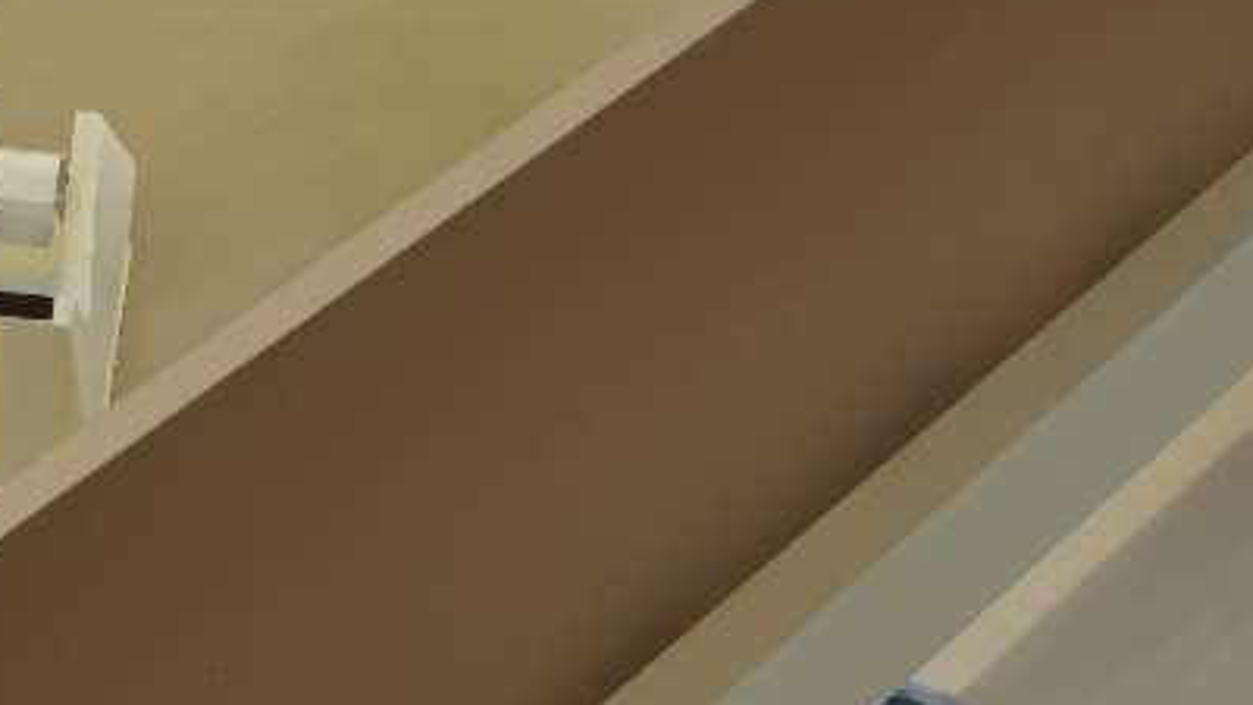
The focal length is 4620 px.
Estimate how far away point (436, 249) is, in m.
0.796
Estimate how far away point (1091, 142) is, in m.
1.030
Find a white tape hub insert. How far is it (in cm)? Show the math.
Pixel: (17, 180)
Endpoints: (18, 244), (27, 153)
Size in pixels = √((27 − 18)² + (244 − 153)²) = 91 px
True size ≈ 2.4 cm
Depth = focal length × true size / size in pixels = 4620 × 2.4 / 91 = 121.8 cm
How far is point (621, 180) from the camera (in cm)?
84.2
